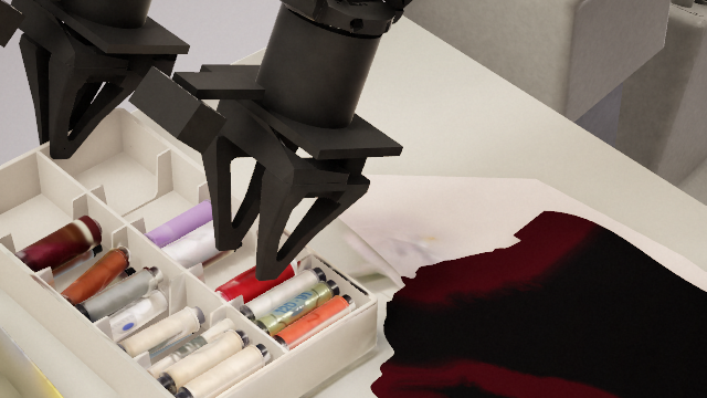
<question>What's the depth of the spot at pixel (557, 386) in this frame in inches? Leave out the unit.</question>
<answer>39.3</answer>
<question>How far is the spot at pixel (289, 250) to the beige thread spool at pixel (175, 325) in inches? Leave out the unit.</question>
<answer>3.2</answer>
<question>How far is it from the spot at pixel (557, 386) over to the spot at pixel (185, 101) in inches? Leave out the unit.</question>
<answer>10.6</answer>
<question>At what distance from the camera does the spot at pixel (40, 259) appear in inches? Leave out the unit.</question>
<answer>41.4</answer>
